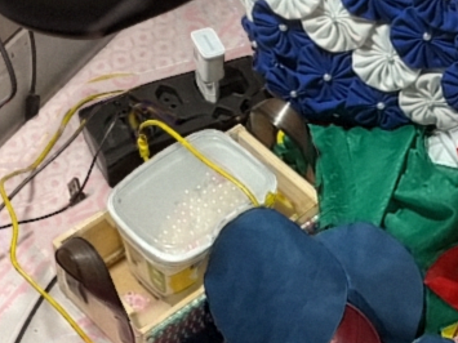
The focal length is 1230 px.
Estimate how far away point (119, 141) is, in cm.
104.5
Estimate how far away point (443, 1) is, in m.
0.887
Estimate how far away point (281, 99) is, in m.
1.016
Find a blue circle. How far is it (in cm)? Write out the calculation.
Position in the image: (281, 264)
Opposite edges: (211, 247), (332, 337)
Apparent size = sqrt((332 - 211)**2 + (337 - 247)**2) = 151 px
True size ~ 11.3 cm
Depth = focal length * true size / apparent size = 1230 * 11.3 / 151 = 92.0 cm
